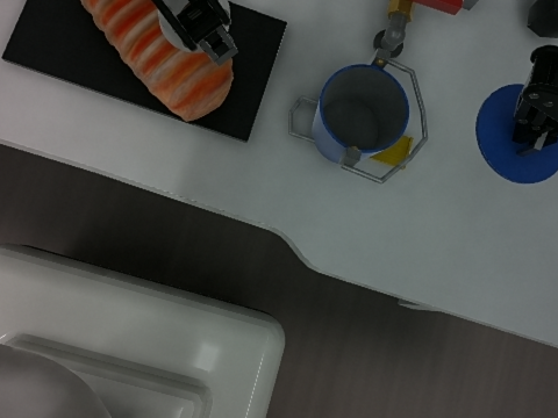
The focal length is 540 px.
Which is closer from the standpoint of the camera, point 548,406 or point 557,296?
point 557,296

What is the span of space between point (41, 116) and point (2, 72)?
0.04 m

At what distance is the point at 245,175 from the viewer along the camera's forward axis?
1.412 ft

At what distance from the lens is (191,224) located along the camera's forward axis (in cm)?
115.6

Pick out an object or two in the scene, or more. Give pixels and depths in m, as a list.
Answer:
- stone (545,14): 0.458 m
- blue container (357,109): 0.438 m

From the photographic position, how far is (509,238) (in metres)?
0.45

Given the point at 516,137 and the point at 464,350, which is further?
the point at 464,350

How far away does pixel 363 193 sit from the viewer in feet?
1.45

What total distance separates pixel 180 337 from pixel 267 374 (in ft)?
0.48

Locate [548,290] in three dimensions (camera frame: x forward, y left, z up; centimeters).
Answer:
(44.7, -22.4, -6.8)

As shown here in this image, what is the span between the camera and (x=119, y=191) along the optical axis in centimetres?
114.8

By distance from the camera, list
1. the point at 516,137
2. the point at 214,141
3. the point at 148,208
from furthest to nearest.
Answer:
the point at 148,208
the point at 214,141
the point at 516,137

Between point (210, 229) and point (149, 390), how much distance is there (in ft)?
1.45

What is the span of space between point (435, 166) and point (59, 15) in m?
0.32

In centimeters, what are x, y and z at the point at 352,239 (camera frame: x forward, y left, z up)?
(43.3, -5.9, -2.5)

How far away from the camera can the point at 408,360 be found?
1169mm

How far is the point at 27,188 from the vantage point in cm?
112.6

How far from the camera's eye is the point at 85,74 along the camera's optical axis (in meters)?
0.42
